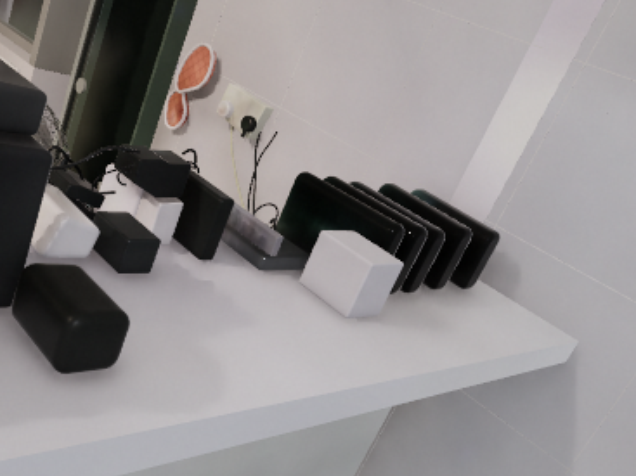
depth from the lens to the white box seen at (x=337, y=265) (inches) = 35.0
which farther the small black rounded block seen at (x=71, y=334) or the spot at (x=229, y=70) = spot at (x=229, y=70)
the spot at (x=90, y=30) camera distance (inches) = 94.1
